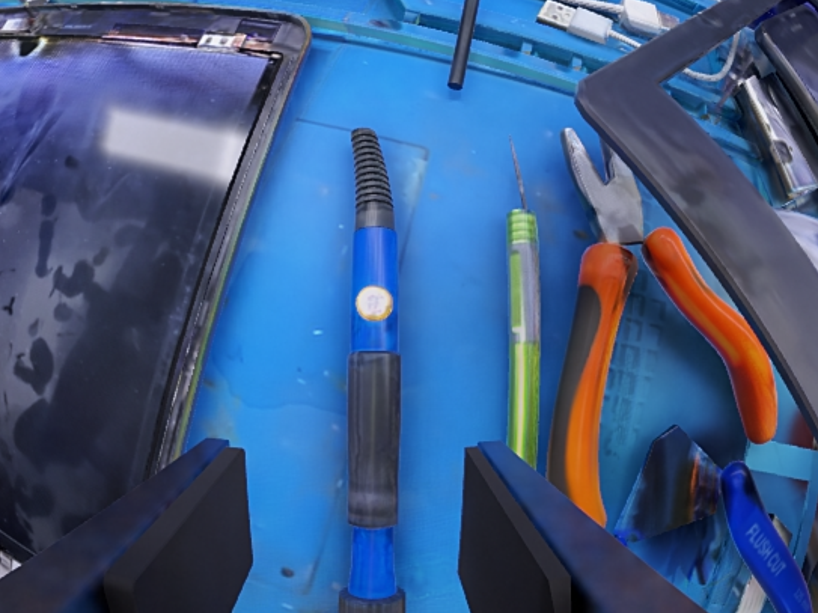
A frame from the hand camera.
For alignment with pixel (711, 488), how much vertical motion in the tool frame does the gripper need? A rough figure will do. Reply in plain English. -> It's 0.03 metres down.
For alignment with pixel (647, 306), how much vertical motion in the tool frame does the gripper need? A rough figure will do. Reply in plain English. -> It's 0.03 metres up.
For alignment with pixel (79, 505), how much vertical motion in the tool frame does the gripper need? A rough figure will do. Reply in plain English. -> It's 0.03 metres down.
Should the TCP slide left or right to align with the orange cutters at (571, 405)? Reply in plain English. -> The orange cutters at (571, 405)? right.
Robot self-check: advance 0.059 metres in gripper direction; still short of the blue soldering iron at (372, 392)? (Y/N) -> N
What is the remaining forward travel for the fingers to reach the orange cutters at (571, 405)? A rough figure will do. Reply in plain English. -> 0.04 metres along the approach axis.
